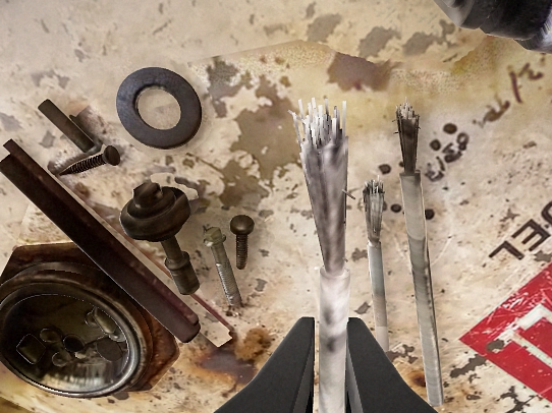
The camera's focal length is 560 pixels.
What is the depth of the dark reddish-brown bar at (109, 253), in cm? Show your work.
Physical span ~ 9.9 cm
Opposite edges: (7, 156), (195, 335)
Apparent span = sqrt((195 - 7)**2 + (335 - 156)**2) = 260 px
Distance from the camera = focal length * physical span / apparent span = 560 * 9.9 / 260 = 21.3 cm
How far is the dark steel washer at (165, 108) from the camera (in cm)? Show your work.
Physical span ~ 3.0 cm
Opposite edges: (116, 108), (201, 108)
Apparent span = 201 - 116 = 85 px
Distance from the camera = focal length * physical span / apparent span = 560 * 3.0 / 85 = 19.8 cm
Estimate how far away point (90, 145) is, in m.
0.20
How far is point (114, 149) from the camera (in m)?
0.20
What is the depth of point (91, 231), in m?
0.21
